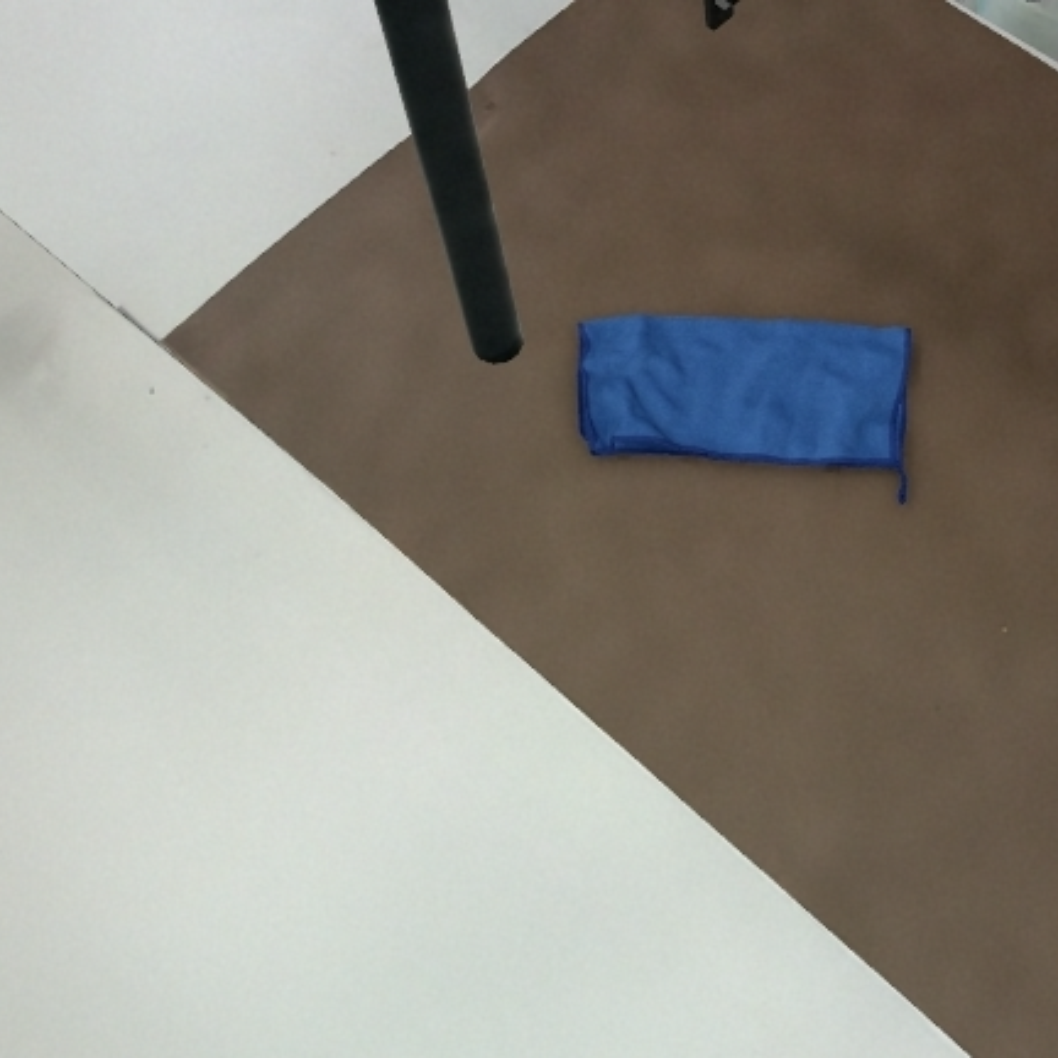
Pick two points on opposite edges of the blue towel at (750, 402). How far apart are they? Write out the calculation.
Real span ≈ 28.8 cm
Opposite edges: (578, 387), (906, 416)
Apparent span = √((906 - 578)² + (416 - 387)²) = 329 px
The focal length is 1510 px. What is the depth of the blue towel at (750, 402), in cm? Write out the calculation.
Depth = focal length × real span / apparent span = 1510 × 28.8 / 329 = 132.2 cm
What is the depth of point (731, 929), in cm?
113.6
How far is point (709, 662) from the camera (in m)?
1.227
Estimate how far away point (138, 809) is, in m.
1.177
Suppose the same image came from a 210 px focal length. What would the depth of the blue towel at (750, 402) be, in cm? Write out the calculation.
Depth = focal length × real span / apparent span = 210 × 28.8 / 329 = 18.4 cm
